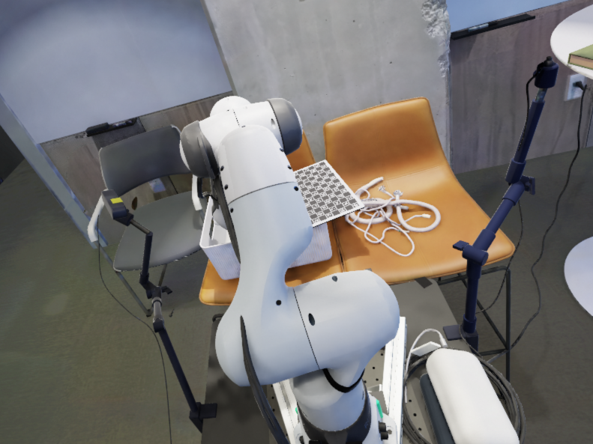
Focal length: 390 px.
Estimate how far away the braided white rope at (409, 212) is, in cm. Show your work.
Actual size: about 15.7 cm
Opposite edges: (389, 203), (437, 225)
Size in pixels = sqrt((437 - 389)^2 + (225 - 203)^2) = 53 px
Depth = focal length * actual size / size in pixels = 390 * 15.7 / 53 = 115.5 cm
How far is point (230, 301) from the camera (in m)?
1.187
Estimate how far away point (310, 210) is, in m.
1.128
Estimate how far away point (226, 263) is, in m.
1.180
